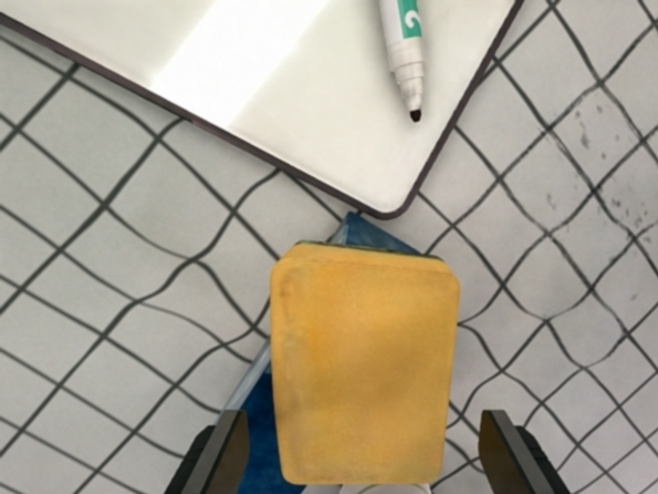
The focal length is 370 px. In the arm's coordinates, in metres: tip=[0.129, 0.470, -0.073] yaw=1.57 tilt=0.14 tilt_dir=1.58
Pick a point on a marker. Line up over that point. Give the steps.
Marker: at (404, 28)
Where the gripper would land: (357, 394)
Gap right in the picture ≈ 0.028 m
Gap up in the picture ≈ 0.151 m
Picture right, in the arm's axes = (cos(yaw), sin(yaw)) = (cos(1.57), sin(1.57)) = (0.001, 1.000)
Picture up, in the arm's axes = (-sin(yaw), cos(yaw)) = (-1.000, 0.001)
Move = gap right · picture right + gap up · picture up = 0.028 · (0.001, 1.000) + 0.151 · (-1.000, 0.001) = (-0.151, 0.028) m
Goal = tip + move = (0.129, 0.470) + (-0.151, 0.028) = (-0.022, 0.498) m
Distance to move = √((-0.151)² + 0.028²) = 0.154 m
Lined up before moving (within 0.02 m)? 0.154 ≥ 0.02, so no
